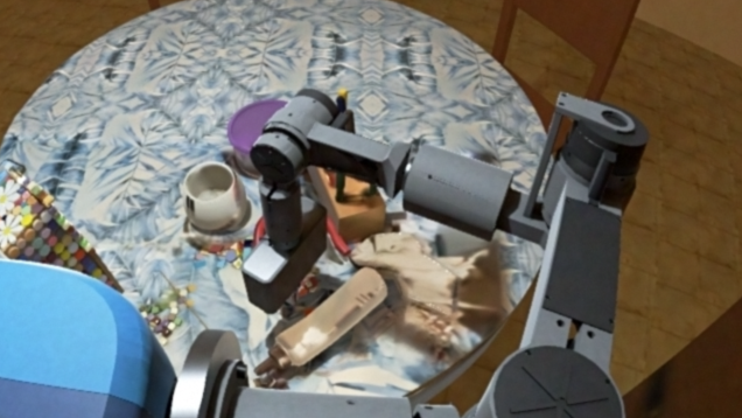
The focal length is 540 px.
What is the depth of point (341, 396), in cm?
34.5
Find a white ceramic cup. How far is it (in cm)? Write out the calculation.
Location: (218, 209)
Opposite edges: (210, 161), (218, 232)
Apparent size = sqrt((218 - 210)^2 + (232 - 161)^2) = 71 px
Real size ≈ 12.0 cm
Distance = focal length * real size / apparent size = 540 * 12.0 / 71 = 91.3 cm
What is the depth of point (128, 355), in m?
0.289
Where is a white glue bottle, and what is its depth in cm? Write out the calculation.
Location: (327, 331)
Opposite edges: (287, 353), (382, 277)
Apparent size = sqrt((382 - 287)^2 + (353 - 277)^2) = 122 px
Real size ≈ 17.9 cm
Distance = focal length * real size / apparent size = 540 * 17.9 / 122 = 79.2 cm
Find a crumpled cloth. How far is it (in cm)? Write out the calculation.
Location: (421, 281)
Opposite edges: (364, 240), (453, 295)
Apparent size = sqrt((453 - 364)^2 + (295 - 240)^2) = 105 px
Real size ≈ 17.1 cm
Distance = focal length * real size / apparent size = 540 * 17.1 / 105 = 87.9 cm
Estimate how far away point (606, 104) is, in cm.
39.4
